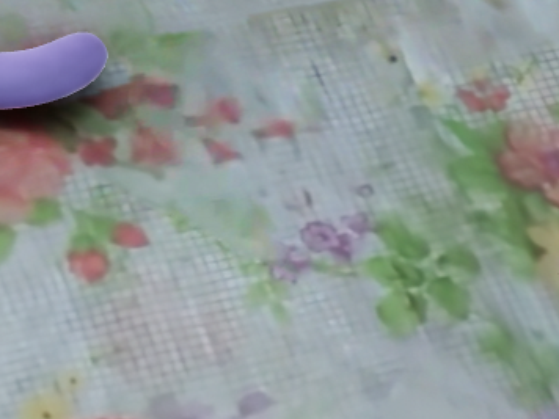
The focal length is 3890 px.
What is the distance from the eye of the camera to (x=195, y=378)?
1255mm

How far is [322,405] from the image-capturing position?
49.43 inches

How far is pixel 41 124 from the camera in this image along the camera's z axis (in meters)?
1.312

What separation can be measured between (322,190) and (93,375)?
0.375ft

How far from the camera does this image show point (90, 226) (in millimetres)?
1288

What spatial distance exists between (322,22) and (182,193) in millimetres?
96

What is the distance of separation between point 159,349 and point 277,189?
0.082 m

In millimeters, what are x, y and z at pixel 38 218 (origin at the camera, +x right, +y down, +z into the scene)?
(-80, 3, 1286)

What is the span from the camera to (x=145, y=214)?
4.250 ft

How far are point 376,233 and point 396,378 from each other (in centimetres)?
6.1

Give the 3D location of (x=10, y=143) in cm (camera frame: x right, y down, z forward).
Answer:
(-9.0, -2.2, 130.5)

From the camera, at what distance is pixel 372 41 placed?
135.9 centimetres

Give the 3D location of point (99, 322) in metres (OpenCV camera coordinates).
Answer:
(-0.058, 0.037, 1.264)

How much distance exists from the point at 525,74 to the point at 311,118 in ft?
0.267

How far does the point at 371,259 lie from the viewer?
1296mm

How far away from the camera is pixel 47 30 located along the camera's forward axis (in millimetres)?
1339

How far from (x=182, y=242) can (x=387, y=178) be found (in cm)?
7.8

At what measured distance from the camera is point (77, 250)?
1281 mm

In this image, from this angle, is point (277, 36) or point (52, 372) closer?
point (52, 372)
